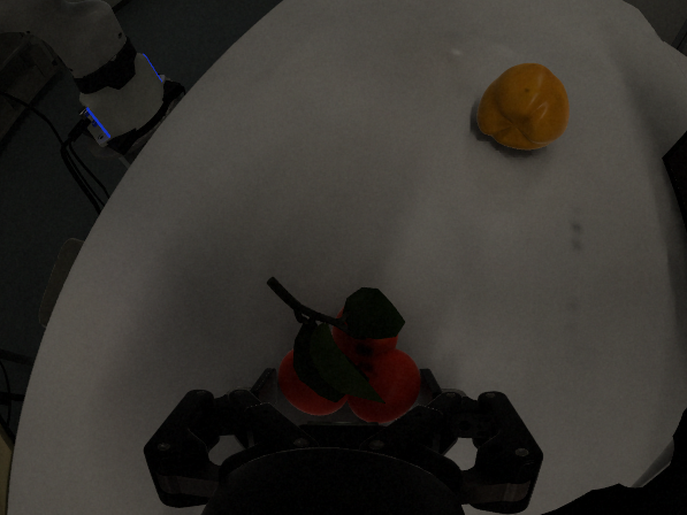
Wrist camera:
Ignoring sideways offset, the yellow bell pepper is ahead of the fingertips along the approach axis by 0.035 m.
Ignoring sideways offset, the spot at pixel column 189, row 138 is ahead of the fingertips along the approach axis by 0.094 m.
Ignoring sideways offset, the spot at pixel column 436, row 143 is ahead of the fingertips along the approach axis by 0.083 m.
Ignoring sideways offset, the spot at pixel column 134, row 351 is ahead of the fingertips along the approach axis by 0.008 m.
The left/right gap between the gripper fingers and the yellow bell pepper measures 0.139 m right.
To bring the tool in line with the spot at pixel column 436, row 143, nudge it right.
Horizontally, the spot at pixel column 189, row 138 is offset from the gripper to the left.
With respect to the gripper tips, the lateral displacement of the spot at pixel column 134, row 351 is 0.167 m left.
